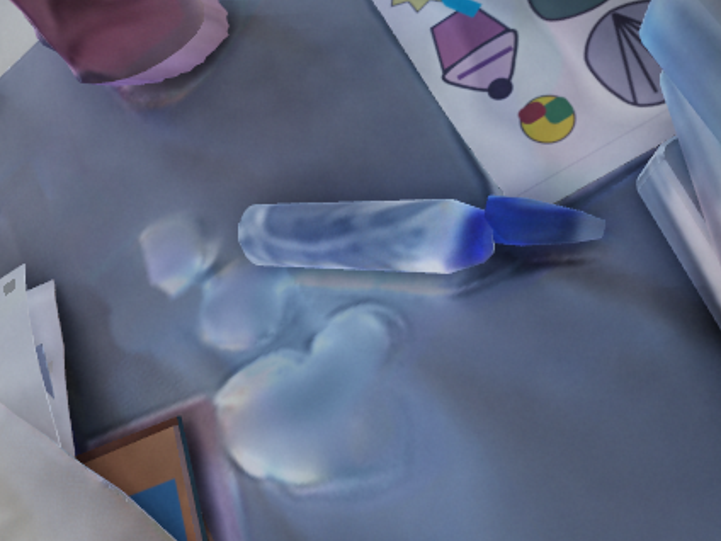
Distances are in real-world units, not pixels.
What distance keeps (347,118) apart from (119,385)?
17.3 centimetres

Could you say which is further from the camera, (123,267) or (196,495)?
(123,267)

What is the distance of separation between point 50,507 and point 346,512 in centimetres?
12.6

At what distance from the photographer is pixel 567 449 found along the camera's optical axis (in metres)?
0.125

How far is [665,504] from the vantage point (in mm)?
110

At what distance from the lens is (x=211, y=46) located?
9.01 inches

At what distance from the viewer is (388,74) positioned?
0.190 meters

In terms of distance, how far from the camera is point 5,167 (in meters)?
0.277

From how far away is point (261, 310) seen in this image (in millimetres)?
185

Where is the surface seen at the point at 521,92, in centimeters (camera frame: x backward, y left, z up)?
(-16.2, -6.8, 7.3)

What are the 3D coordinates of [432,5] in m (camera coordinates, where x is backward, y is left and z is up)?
(-0.187, -0.035, 0.118)

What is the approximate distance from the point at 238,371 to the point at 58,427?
8.8cm

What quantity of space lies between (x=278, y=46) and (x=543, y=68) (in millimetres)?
133

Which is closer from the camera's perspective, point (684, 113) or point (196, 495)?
point (684, 113)

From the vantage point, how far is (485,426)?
0.137 m

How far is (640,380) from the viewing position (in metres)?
0.122

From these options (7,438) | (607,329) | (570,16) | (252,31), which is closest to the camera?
(607,329)
